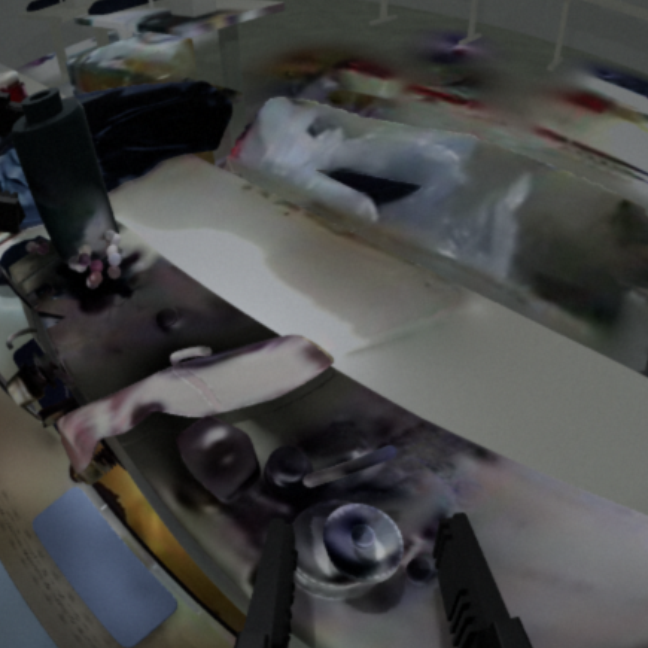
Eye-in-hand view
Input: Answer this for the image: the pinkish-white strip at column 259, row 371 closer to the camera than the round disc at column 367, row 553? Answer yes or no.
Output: no
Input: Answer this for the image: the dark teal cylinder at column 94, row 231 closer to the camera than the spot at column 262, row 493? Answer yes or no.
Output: no
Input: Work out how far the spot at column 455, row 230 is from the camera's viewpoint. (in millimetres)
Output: That's 687 millimetres.
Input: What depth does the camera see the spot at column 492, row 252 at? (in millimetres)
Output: 660 millimetres, roughly.
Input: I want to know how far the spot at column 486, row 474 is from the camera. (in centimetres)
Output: About 14.5 centimetres.
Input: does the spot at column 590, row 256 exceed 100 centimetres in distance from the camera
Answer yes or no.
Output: no
